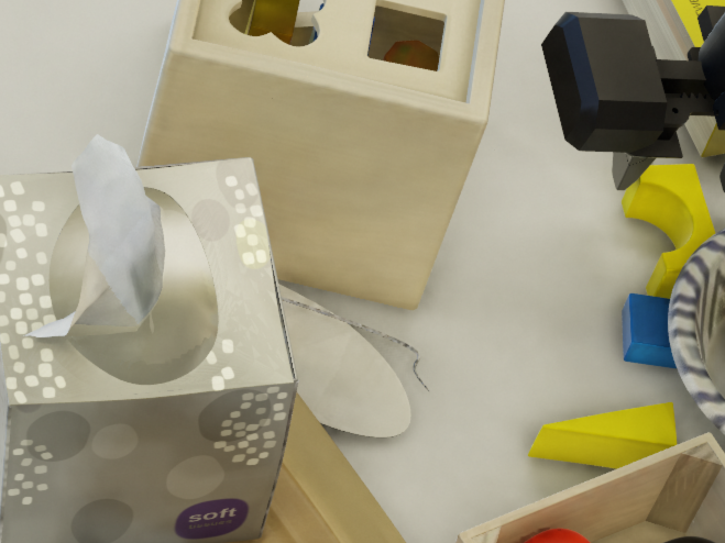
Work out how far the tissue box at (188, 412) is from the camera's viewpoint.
1.36 m.

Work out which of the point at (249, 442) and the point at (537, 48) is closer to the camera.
The point at (249, 442).

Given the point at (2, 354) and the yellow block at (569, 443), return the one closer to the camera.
The point at (2, 354).

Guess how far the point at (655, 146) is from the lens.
1.58 m.

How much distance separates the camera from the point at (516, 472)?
1.58 m.

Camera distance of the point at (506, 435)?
1.59 m.

